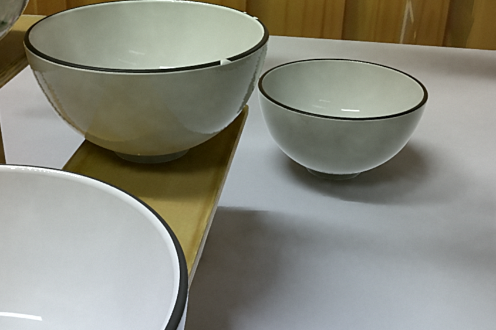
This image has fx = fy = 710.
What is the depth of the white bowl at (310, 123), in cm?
45.7
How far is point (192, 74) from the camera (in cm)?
29.0
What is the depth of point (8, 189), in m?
0.209
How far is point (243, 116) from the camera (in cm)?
39.9
